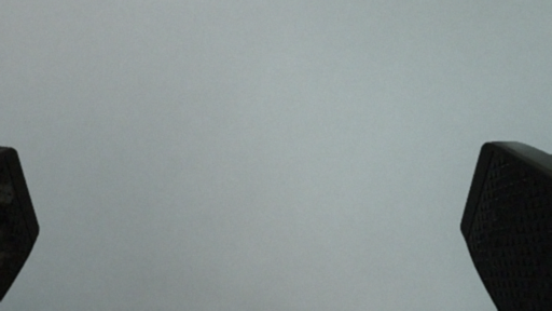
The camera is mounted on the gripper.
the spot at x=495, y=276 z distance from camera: 0.079 m
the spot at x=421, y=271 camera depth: 0.168 m
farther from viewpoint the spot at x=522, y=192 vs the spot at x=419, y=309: The spot at x=419, y=309
